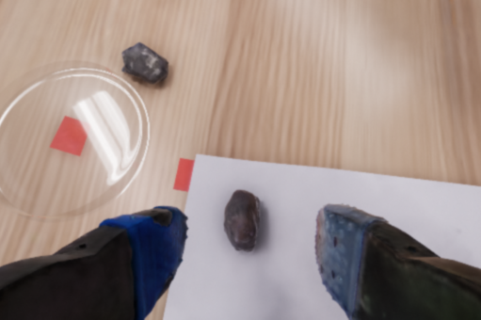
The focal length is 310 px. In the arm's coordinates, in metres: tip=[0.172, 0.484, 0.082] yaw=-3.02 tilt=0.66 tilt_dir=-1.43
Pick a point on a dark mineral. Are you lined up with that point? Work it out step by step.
Dark mineral: pixel (238, 207)
Spot straight below the gripper: (252, 224)
Error right in the image ≈ -0.007 m
Error up in the image ≈ 0.008 m
Image right, in the arm's axes = (cos(yaw), sin(yaw)) = (cos(-3.02), sin(-3.02)) = (-0.993, -0.121)
Image up, in the arm's axes = (-sin(yaw), cos(yaw)) = (0.121, -0.993)
Move = error right × image right + error up × image up = -0.007 × (-0.993, -0.121) + 0.008 × (0.121, -0.993) = (0.008, -0.007) m
New position = tip + move = (0.172, 0.484) + (0.008, -0.007) = (0.180, 0.477) m
Length of the move = √(0.008² + (-0.007)²) = 0.011 m
Lined up (within 0.02 m)? 0.011 < 0.02, so yes
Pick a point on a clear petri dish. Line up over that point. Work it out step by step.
Clear petri dish: pixel (49, 112)
Spot straight below the gripper: (252, 224)
Error right in the image ≈ -0.127 m
Error up in the image ≈ 0.069 m
Image right, in the arm's axes = (cos(yaw), sin(yaw)) = (cos(-3.02), sin(-3.02)) = (-0.993, -0.121)
Image up, in the arm's axes = (-sin(yaw), cos(yaw)) = (0.121, -0.993)
Move = error right × image right + error up × image up = -0.127 × (-0.993, -0.121) + 0.069 × (0.121, -0.993) = (0.134, -0.053) m
New position = tip + move = (0.172, 0.484) + (0.134, -0.053) = (0.306, 0.431) m
Length of the move = √(0.134² + (-0.053)²) = 0.144 m
Lined up already (within 0.02 m)? 0.144 ≥ 0.02, so no
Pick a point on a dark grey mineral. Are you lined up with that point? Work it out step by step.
Dark grey mineral: pixel (157, 67)
Spot straight below the gripper: (252, 224)
Error right in the image ≈ -0.060 m
Error up in the image ≈ 0.096 m
Image right, in the arm's axes = (cos(yaw), sin(yaw)) = (cos(-3.02), sin(-3.02)) = (-0.993, -0.121)
Image up, in the arm's axes = (-sin(yaw), cos(yaw)) = (0.121, -0.993)
Move = error right × image right + error up × image up = -0.060 × (-0.993, -0.121) + 0.096 × (0.121, -0.993) = (0.071, -0.088) m
New position = tip + move = (0.172, 0.484) + (0.071, -0.088) = (0.243, 0.396) m
Length of the move = √(0.071² + (-0.088)²) = 0.113 m
Lined up (within 0.02 m)? 0.113 ≥ 0.02, so no
